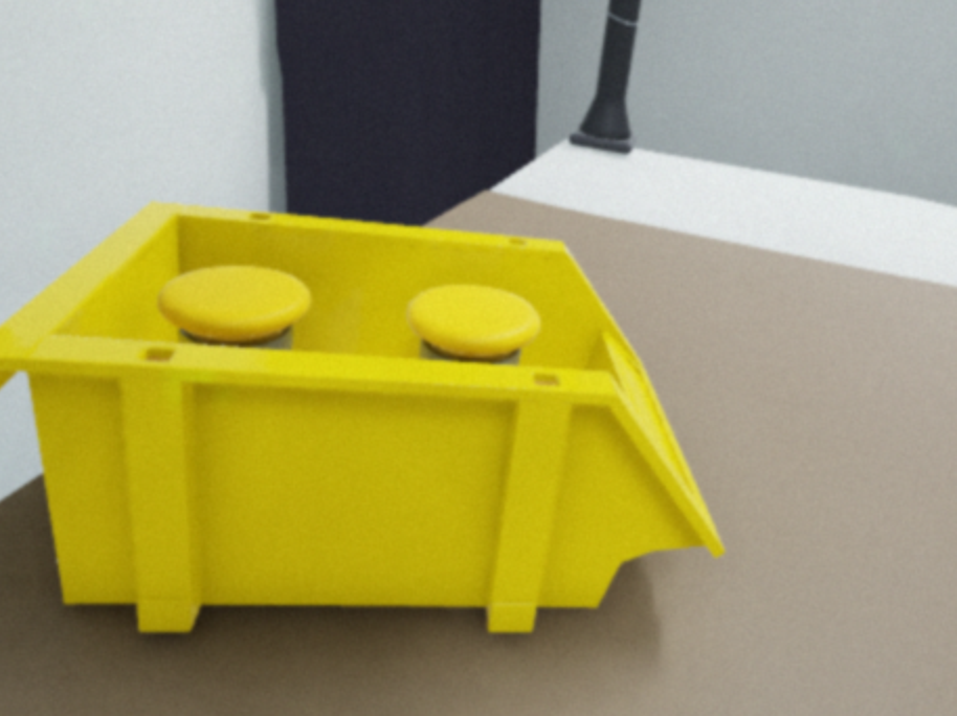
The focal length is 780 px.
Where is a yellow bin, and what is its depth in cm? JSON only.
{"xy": [156, 507], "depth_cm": 18.4}
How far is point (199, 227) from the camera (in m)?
0.26
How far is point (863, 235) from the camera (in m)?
0.68
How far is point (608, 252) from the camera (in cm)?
53.2
